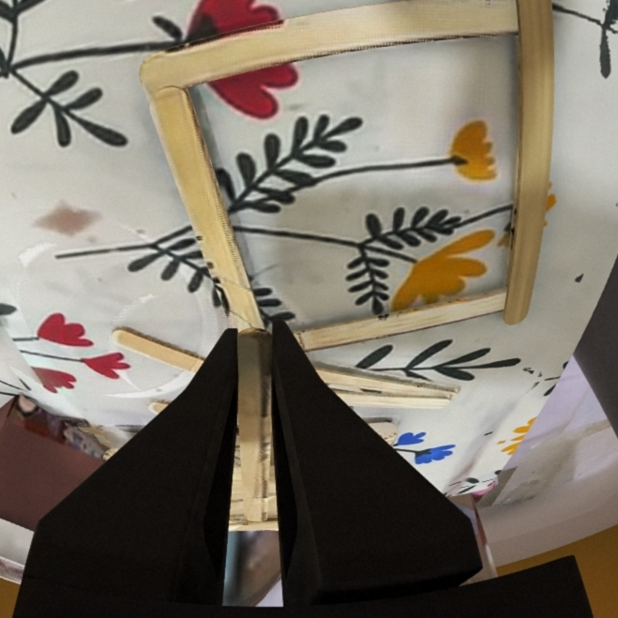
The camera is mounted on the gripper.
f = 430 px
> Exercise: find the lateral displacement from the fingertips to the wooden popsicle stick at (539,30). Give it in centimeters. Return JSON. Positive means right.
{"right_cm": 8.1}
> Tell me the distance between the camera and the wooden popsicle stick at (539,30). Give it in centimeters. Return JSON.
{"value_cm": 9.2}
